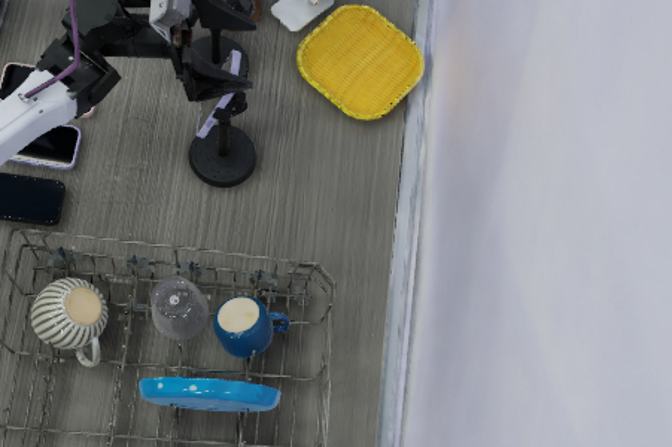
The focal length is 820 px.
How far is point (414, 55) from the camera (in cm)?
151.2
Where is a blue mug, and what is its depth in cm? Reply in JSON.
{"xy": [240, 321], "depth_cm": 120.0}
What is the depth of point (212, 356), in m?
1.298
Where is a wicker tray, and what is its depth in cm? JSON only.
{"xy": [367, 61], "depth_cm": 150.2}
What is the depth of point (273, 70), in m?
1.464
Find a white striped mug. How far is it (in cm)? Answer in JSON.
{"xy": [70, 325], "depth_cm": 114.2}
